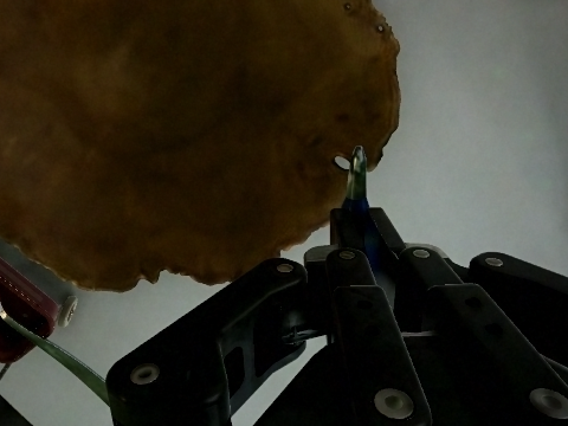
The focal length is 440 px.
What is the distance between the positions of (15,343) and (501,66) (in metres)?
0.36

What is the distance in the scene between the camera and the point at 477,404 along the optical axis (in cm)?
7.8

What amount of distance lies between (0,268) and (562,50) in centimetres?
36.5

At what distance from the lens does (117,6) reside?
235mm

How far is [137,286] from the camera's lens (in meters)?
0.31

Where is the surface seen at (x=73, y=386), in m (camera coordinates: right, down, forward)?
(-0.163, 0.134, 0.337)

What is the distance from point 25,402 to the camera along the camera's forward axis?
1.112ft

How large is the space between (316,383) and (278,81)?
0.19 meters

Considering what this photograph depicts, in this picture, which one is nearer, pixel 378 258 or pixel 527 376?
pixel 527 376

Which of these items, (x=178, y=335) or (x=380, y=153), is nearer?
(x=178, y=335)

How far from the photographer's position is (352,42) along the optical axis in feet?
0.72

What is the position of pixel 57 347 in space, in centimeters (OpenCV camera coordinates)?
(-14.0, 8.3, 26.8)

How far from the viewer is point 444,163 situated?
0.29 m

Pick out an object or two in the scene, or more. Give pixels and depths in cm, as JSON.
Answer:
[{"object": "blue pen", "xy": [354, 192], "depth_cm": 16.1}]

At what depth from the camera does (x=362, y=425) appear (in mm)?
67

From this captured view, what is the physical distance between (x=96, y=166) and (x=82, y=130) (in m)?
0.02

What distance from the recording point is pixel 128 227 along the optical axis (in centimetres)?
25.6

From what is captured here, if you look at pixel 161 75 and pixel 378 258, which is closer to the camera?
pixel 378 258
